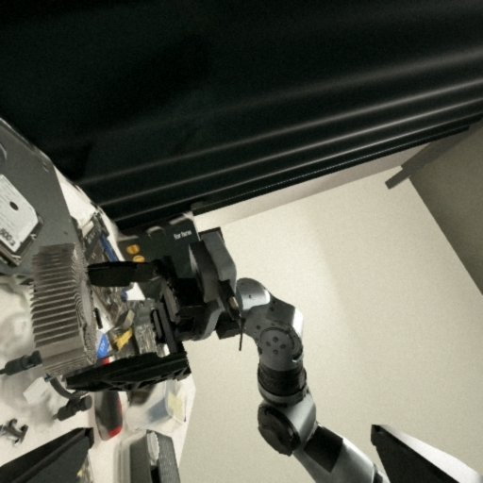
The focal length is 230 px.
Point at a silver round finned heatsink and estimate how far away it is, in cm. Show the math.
Pixel: (66, 268)
Endpoints: (54, 245), (69, 372)
Size in pixels = √((69 − 54)² + (372 − 245)²) = 128 px
Actual size ≈ 8.0 cm
Distance = focal length × actual size / size in pixels = 230 × 8.0 / 128 = 14.4 cm
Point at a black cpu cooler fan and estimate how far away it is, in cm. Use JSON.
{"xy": [75, 401], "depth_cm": 25.3}
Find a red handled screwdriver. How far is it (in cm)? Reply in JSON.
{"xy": [107, 417], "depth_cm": 30.5}
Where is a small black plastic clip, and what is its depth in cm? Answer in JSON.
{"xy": [18, 433], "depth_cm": 20.1}
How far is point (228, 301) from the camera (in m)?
0.17
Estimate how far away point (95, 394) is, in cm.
31.9
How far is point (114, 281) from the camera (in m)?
0.22
